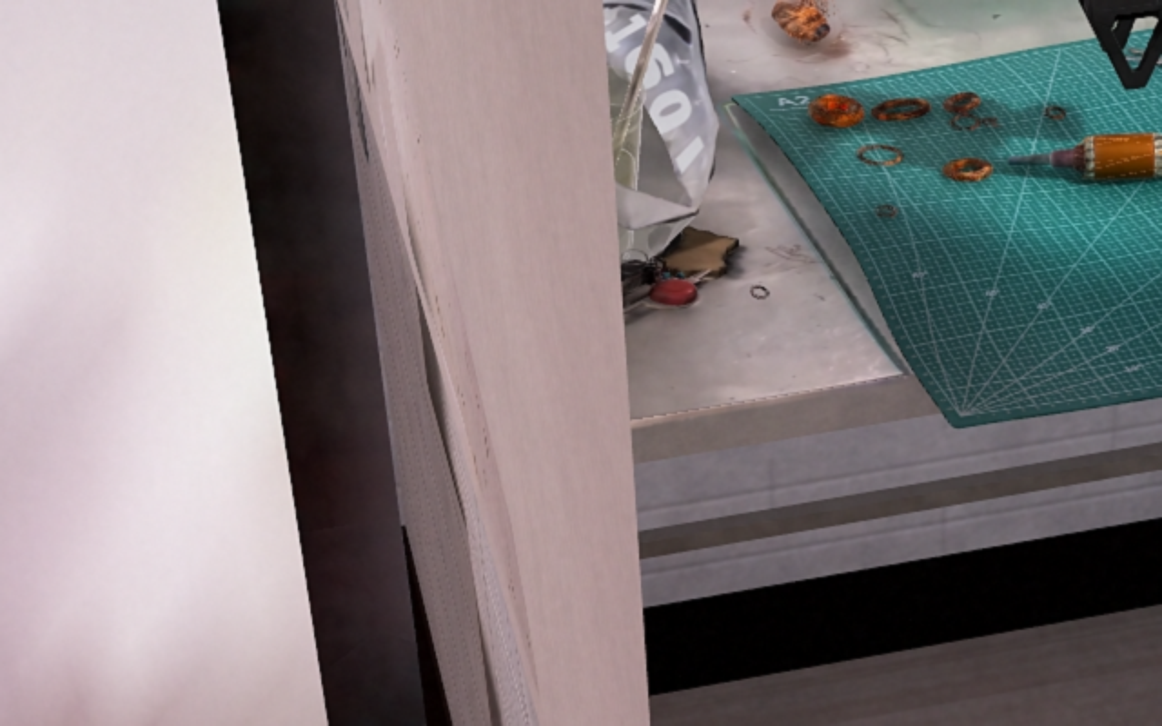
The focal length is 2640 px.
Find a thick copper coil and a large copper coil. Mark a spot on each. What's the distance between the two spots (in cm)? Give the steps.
Thick copper coil: pixel (977, 164), depth ≈ 190.1 cm
Large copper coil: pixel (837, 115), depth ≈ 195.7 cm
Difference in the image plane ≈ 10.3 cm
Depth difference = 195.7 − 190.1 = 5.6 cm
Total distance = √(difference in the image plane² + depth difference²) = √(10.3² + 5.6²) = 11.7 cm
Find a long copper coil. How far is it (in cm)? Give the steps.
Pixel: (876, 113)
Opposite edges: (870, 112), (930, 106)
Size in pixels = √((930 − 870)² + (112 − 106)²) = 60 px
Physical size ≈ 4.7 cm
Depth = focal length × physical size ÷ size in pixels = 2640 × 4.7 ÷ 60 = 206.8 cm
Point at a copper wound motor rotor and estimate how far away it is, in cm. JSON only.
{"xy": [1128, 166], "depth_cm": 187.1}
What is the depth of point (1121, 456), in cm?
252.3
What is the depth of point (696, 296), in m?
1.799
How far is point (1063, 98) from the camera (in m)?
1.992
